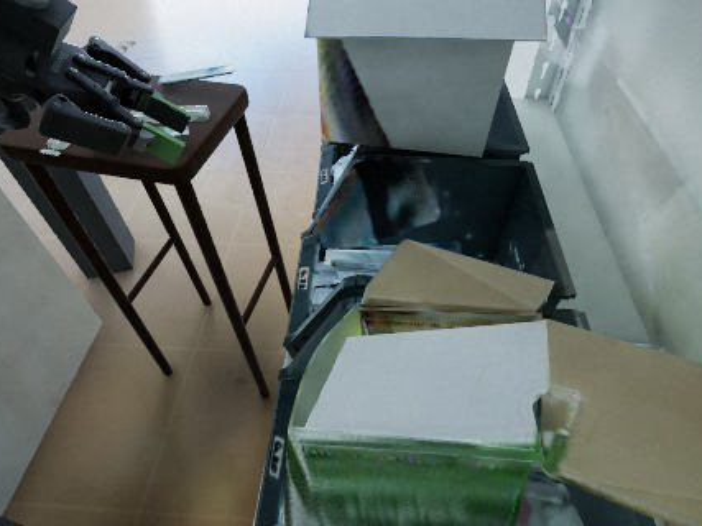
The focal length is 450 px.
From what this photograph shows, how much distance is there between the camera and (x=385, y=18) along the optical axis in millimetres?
237

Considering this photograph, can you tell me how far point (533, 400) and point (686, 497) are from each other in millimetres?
41

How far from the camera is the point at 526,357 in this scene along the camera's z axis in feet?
0.44

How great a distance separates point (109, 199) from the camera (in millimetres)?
1348

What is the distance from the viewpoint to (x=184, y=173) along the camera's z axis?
1.984 feet

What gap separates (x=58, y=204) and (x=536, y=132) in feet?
2.43

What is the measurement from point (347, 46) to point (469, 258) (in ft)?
0.58

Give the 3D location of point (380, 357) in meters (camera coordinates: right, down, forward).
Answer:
(0.010, 0.032, 0.153)

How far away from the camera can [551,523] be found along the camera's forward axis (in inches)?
8.48

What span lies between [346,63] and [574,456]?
0.29 m

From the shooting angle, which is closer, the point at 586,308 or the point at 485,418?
the point at 485,418

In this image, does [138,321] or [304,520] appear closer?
[304,520]

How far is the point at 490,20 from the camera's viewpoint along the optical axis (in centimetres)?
23.2

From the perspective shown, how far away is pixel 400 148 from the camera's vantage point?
1.247ft

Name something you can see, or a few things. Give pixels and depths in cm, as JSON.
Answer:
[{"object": "stool", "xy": [160, 171], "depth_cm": 59.7}, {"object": "blue medical packet", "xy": [229, 69], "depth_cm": 69.8}]

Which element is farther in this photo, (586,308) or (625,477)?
(586,308)

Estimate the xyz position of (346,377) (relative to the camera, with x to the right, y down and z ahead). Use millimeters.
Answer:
(-2, 39, 155)

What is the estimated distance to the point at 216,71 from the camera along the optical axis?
0.70 meters
